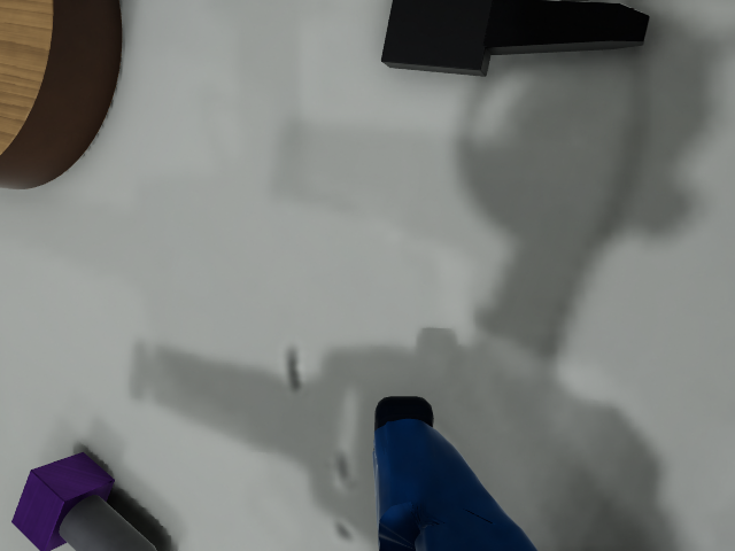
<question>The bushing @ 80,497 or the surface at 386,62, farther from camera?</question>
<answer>The bushing @ 80,497.</answer>
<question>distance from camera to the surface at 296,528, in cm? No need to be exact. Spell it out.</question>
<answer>Seventeen centimetres.</answer>
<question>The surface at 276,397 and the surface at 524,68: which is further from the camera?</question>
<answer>The surface at 276,397.</answer>
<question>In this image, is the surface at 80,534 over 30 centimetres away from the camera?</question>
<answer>Nope.</answer>
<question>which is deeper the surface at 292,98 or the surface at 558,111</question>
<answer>The surface at 292,98.</answer>
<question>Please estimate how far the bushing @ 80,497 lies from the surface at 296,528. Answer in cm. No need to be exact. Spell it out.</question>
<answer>Seven centimetres.</answer>
